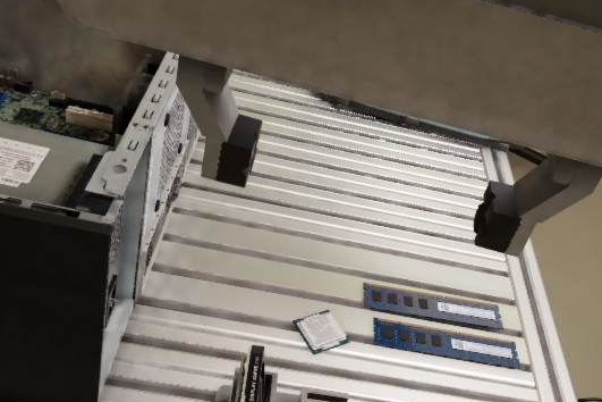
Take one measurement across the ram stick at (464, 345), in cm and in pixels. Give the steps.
True span ≈ 13.3 cm
Edges: (374, 330), (518, 355)
Apparent span = √((518 - 374)² + (355 - 330)²) = 146 px
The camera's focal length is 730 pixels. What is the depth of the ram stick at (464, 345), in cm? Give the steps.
Depth = focal length · true span / apparent span = 730 · 13.3 / 146 = 66.5 cm
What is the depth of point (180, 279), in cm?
62.4
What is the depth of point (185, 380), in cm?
54.6
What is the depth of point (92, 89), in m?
0.763
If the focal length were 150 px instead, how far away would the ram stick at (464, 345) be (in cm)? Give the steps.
Depth = focal length · true span / apparent span = 150 · 13.3 / 146 = 13.7 cm
